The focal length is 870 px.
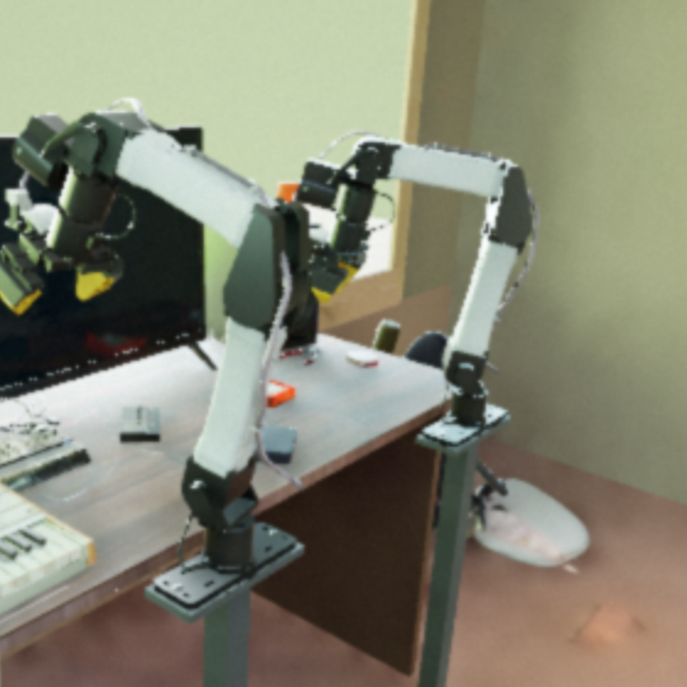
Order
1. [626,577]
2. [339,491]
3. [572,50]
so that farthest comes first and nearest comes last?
[572,50]
[626,577]
[339,491]

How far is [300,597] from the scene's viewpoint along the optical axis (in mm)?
2236

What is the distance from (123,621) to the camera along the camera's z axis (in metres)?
2.182

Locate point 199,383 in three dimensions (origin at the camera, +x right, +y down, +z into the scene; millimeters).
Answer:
(-285, 81, 1709)

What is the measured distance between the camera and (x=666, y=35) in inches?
108.25

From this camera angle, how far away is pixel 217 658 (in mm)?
1117

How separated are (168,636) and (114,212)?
113.1cm

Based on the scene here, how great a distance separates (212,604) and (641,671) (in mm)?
1538

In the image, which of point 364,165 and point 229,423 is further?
point 364,165

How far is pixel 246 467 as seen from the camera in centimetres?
105.2

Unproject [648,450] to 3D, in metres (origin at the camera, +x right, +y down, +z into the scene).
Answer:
(1.064, 0.376, 3.060)

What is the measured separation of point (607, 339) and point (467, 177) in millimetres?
1820

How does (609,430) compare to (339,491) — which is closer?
(339,491)

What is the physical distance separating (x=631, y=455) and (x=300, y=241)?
2451 mm

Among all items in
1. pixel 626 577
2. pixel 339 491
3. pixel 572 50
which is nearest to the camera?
pixel 339 491

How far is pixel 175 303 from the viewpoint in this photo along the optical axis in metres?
1.738

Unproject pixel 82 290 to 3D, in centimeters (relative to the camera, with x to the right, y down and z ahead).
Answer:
(-34.9, -7.0, 114.9)

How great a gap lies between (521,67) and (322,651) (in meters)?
2.045

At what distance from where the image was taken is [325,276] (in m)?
1.449

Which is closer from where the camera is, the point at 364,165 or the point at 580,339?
the point at 364,165

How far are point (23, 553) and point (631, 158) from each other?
243.3 cm

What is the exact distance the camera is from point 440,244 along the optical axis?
323.3 cm

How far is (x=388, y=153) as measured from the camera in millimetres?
1392
